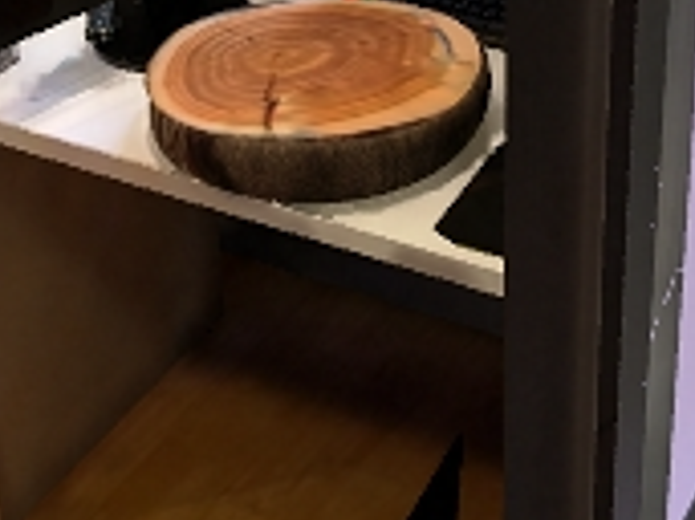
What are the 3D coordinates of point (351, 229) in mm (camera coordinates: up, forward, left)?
(32, 2500, -4)

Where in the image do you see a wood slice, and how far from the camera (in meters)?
(388, 91), 2.567 meters

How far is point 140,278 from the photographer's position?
10.926 feet

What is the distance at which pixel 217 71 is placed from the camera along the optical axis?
262.9 centimetres

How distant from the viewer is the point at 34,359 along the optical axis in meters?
3.136

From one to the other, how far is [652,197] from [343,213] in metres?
1.301

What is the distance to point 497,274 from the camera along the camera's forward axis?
2427mm

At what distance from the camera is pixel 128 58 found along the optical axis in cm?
277.0

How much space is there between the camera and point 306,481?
3.283 m

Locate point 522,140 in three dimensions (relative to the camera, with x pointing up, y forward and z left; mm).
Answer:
(61, 1212, -88)

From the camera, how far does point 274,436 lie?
3.364 metres

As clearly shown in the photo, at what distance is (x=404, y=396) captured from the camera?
3.429m
